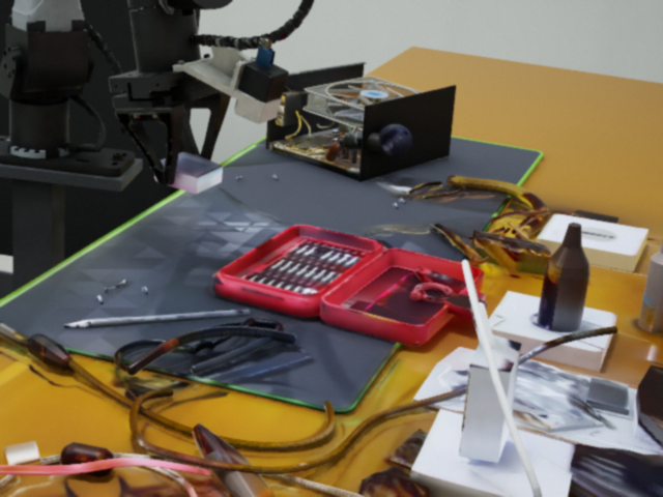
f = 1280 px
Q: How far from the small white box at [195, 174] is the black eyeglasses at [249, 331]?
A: 192 mm.
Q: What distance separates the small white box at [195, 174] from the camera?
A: 1128 mm.
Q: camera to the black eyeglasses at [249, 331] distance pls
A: 1000 mm.
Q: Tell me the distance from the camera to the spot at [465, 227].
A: 1333 mm.
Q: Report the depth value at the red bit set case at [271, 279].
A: 1129 mm.
